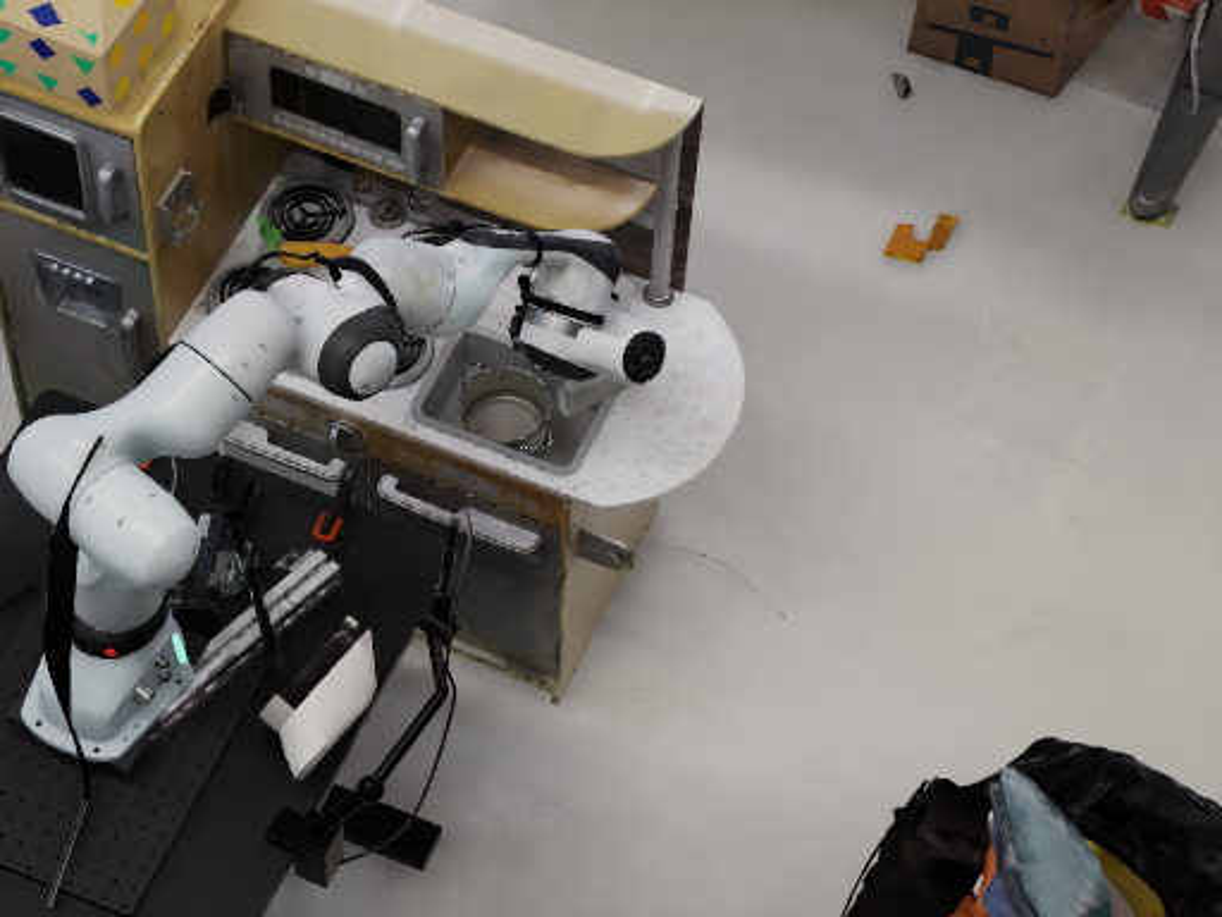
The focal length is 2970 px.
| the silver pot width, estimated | 0.4 feet. |
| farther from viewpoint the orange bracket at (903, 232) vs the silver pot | The orange bracket. |
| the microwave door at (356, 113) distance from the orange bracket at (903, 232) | 4.4 feet. |
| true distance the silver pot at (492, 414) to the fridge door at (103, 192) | 2.1 feet. |
